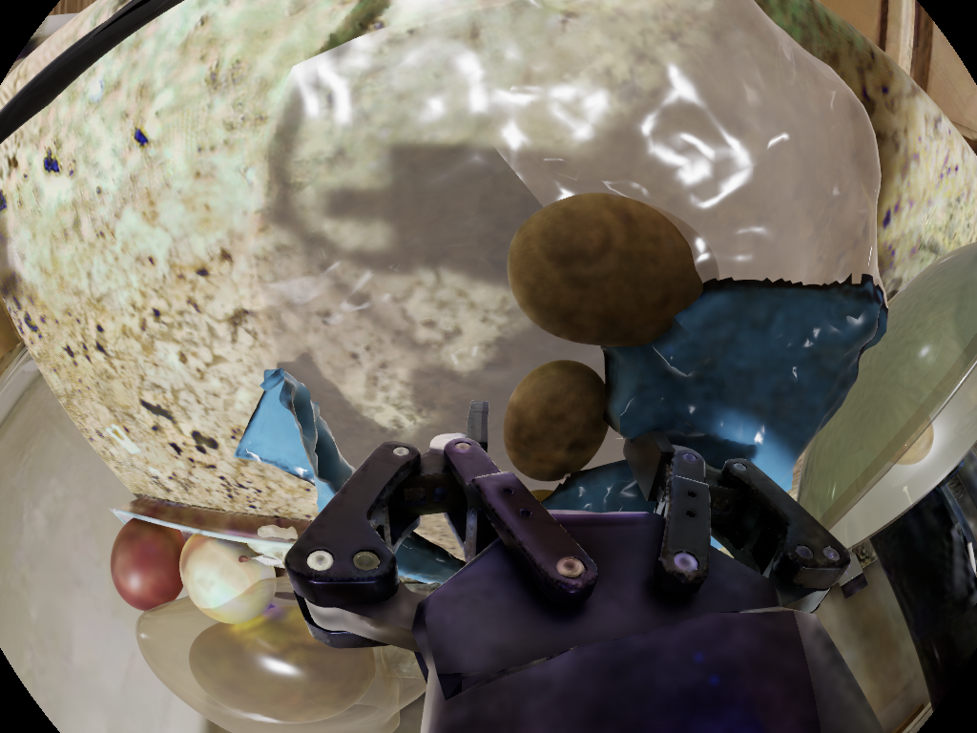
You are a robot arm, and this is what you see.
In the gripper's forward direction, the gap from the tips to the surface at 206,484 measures 2 inches.
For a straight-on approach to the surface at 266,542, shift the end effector 8 inches to the left and 5 inches down.
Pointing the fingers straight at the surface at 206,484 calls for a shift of 10 inches to the left and 4 inches down.
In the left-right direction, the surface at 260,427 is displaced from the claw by 6 inches to the left.
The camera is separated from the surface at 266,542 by 10 inches.
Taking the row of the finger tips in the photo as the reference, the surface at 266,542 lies below it.
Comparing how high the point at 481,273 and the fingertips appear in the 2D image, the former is higher.
